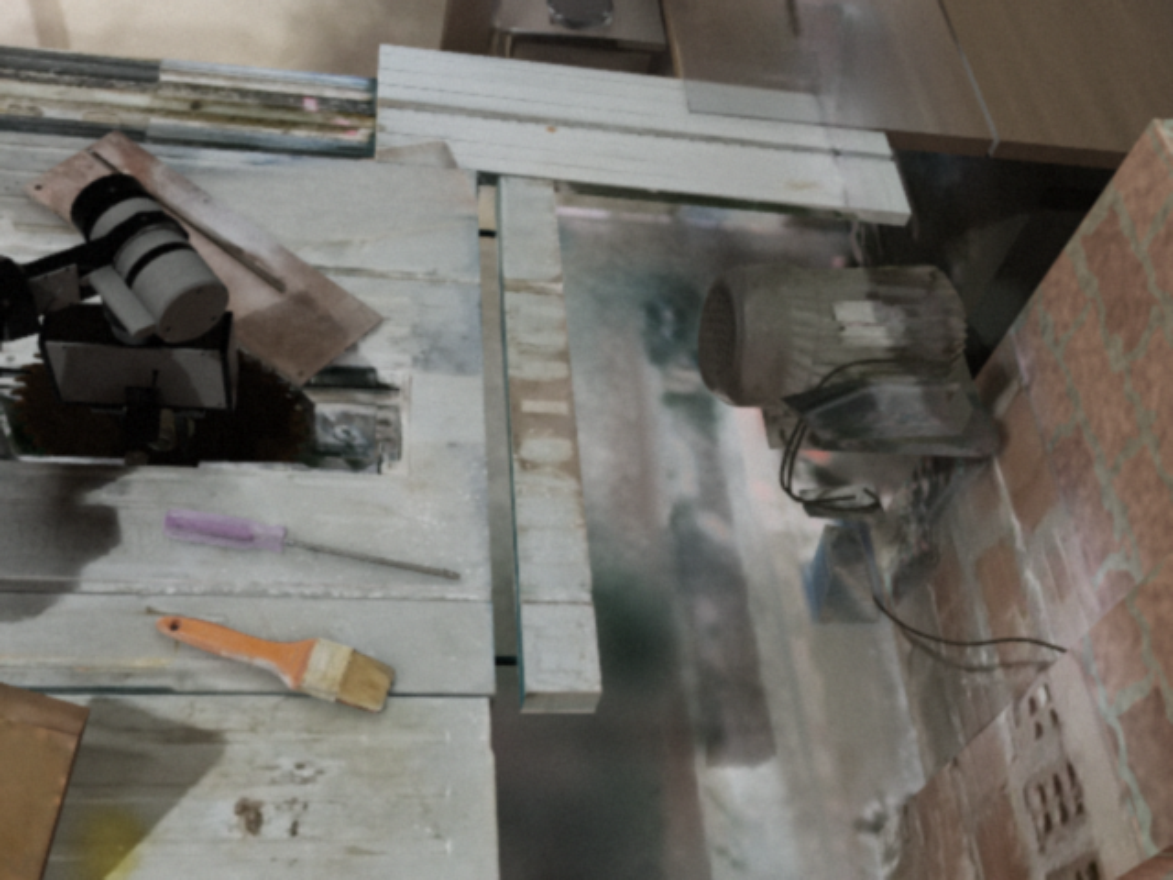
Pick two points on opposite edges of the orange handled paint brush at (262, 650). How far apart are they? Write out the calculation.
Physical size ≈ 18.6 cm
Edge pixels: (157, 619), (390, 689)
Size in the image = sqrt((390 - 157)^2 + (689 - 619)^2) = 243 px
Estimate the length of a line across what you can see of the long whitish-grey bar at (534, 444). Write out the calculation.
Physical size ≈ 6.6 cm
Edge pixels: (506, 446), (576, 442)
Size in the image = sqrt((576 - 506)^2 + (446 - 442)^2) = 70 px
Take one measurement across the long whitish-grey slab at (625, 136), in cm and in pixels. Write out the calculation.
Physical size ≈ 61.1 cm
Edge pixels: (377, 108), (895, 168)
Size in the image = sqrt((895 - 377)^2 + (168 - 108)^2) = 521 px
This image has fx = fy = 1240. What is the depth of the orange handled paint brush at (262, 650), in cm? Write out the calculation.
Distance = focal length * physical size / size in the image = 1240 * 18.6 / 243 = 94.9 cm
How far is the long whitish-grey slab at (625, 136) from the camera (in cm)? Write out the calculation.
Distance = focal length * physical size / size in the image = 1240 * 61.1 / 521 = 145.4 cm
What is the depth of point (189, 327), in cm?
84.5
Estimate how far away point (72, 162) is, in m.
1.227
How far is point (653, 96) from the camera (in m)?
1.479
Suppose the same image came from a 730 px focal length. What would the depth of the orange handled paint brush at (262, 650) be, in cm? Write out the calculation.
Distance = focal length * physical size / size in the image = 730 * 18.6 / 243 = 55.9 cm
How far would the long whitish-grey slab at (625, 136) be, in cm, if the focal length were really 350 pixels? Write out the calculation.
Distance = focal length * physical size / size in the image = 350 * 61.1 / 521 = 41.0 cm
